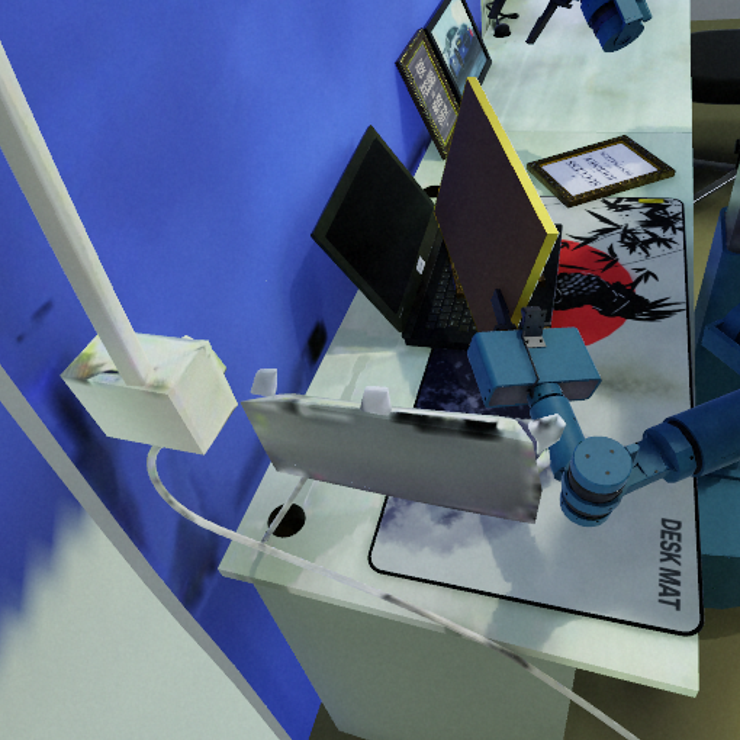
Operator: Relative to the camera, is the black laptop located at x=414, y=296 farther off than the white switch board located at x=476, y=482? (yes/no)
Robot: Yes
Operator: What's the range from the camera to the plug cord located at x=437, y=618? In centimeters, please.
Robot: 76.8 centimeters
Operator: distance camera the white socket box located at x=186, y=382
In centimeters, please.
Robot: 57.1 centimeters
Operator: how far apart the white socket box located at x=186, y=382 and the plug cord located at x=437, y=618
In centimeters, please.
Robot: 41.3 centimeters
